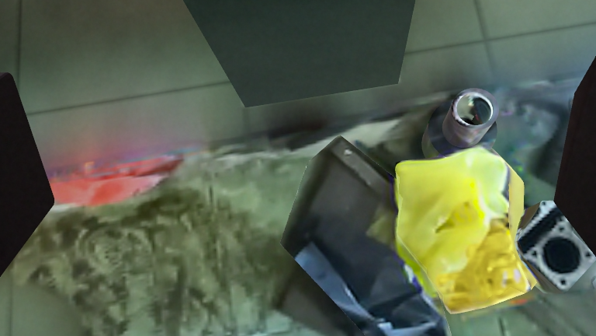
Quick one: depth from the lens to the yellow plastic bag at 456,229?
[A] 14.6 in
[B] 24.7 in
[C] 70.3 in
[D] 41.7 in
[B] 24.7 in
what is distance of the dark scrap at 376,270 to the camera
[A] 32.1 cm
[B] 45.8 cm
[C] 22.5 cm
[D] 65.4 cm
[D] 65.4 cm
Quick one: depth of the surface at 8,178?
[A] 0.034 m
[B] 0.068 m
[B] 0.068 m
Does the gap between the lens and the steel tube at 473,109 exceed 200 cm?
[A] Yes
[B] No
[B] No
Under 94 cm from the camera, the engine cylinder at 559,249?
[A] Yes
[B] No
[A] Yes
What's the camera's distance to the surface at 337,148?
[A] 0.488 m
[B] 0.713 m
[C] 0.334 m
[B] 0.713 m
